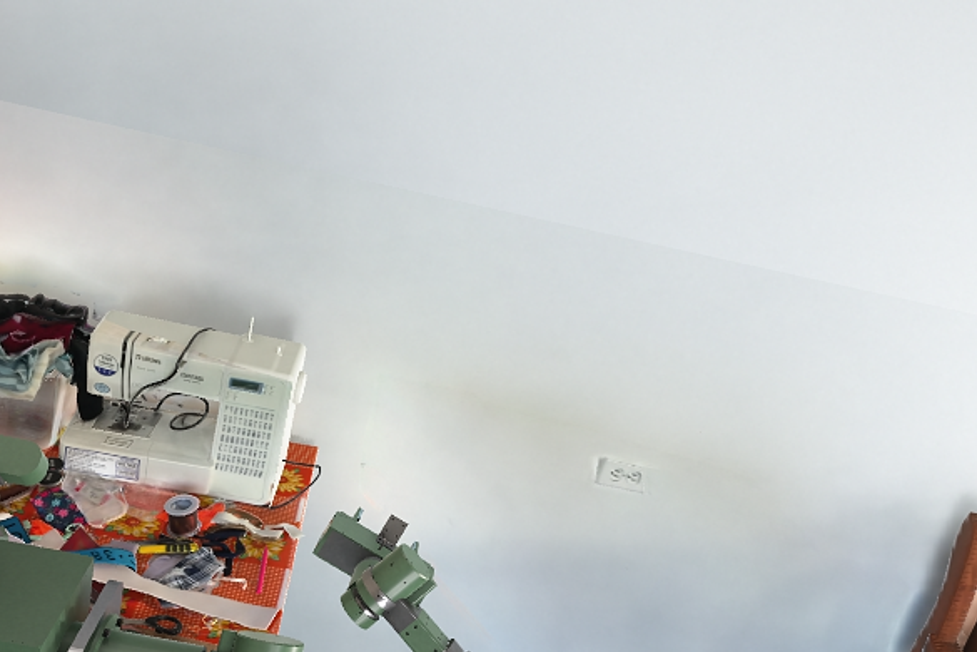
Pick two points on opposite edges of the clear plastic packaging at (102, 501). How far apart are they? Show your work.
Physical size ≈ 12.6 cm
Edge pixels: (61, 487), (126, 510)
Apparent size = √((126 − 61)² + (510 − 487)²) = 69 px
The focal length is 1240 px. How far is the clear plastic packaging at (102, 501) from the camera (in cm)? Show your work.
Depth = focal length × physical size ÷ apparent size = 1240 × 12.6 ÷ 69 = 226.4 cm
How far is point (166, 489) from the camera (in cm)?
236.3
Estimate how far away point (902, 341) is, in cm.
263.2
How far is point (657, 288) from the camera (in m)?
2.54
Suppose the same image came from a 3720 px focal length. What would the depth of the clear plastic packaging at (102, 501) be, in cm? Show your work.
Depth = focal length × physical size ÷ apparent size = 3720 × 12.6 ÷ 69 = 679.3 cm
